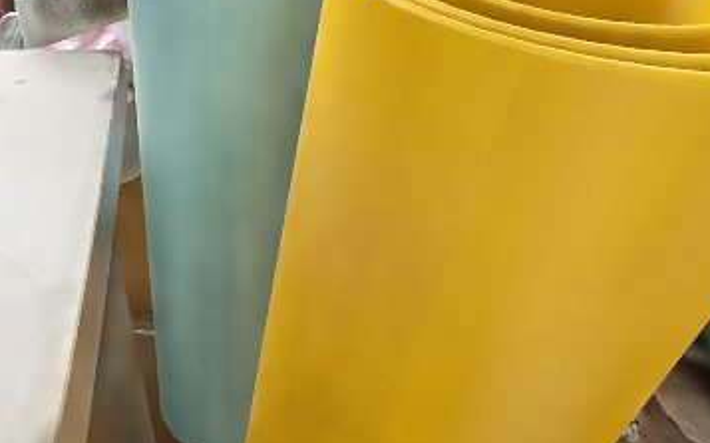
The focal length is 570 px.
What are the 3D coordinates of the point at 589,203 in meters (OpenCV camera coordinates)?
(0.022, -0.002, 0.056)

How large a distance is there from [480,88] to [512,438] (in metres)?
0.045

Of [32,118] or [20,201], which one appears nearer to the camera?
[20,201]

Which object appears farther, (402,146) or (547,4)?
(547,4)

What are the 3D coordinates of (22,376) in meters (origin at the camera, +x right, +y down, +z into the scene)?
(-0.057, 0.027, 0.092)

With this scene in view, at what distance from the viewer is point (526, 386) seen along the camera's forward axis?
7.0cm

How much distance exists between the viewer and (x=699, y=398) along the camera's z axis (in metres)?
0.207

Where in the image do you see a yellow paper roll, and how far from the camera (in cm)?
(601, 179), 5.5 cm

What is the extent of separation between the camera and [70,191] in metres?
0.132

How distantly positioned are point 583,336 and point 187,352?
13.1 cm

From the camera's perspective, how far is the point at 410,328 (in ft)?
0.231

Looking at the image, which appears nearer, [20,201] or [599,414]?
[599,414]

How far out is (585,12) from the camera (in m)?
0.091

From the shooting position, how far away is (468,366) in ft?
0.229

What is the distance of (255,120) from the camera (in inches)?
4.80

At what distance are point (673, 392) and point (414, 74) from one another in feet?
0.640

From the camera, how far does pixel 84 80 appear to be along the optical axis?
0.177 metres
